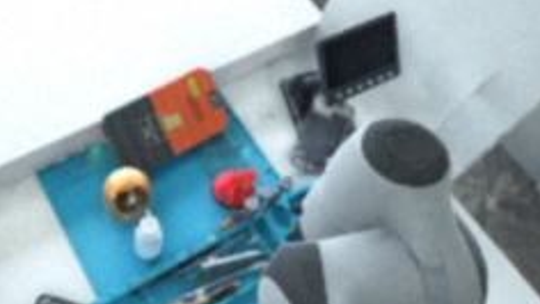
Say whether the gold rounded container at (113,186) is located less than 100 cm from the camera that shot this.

yes

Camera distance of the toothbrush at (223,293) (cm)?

~79.9 cm

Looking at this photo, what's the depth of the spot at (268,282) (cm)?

~47.2 cm

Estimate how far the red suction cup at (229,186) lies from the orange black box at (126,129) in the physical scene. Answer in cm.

~17.5 cm

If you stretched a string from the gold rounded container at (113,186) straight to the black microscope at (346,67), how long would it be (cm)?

~35.4 cm

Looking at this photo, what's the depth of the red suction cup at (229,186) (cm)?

~80.1 cm

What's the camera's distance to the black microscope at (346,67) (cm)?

~80.1 cm

